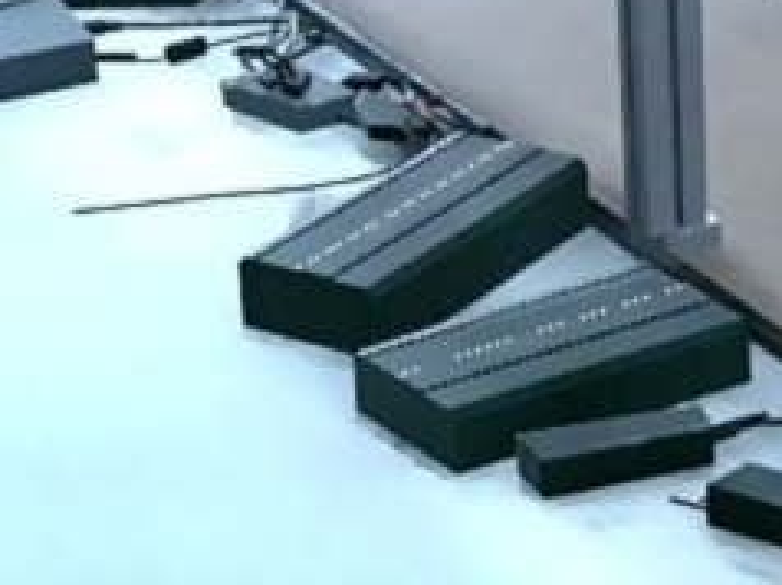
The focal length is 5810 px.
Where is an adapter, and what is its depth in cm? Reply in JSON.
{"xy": [566, 458], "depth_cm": 367.7}
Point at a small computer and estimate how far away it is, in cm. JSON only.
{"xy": [67, 60], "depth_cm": 447.7}
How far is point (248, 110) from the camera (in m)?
4.400
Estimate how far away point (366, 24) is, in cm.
458.2
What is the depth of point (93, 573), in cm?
359.9
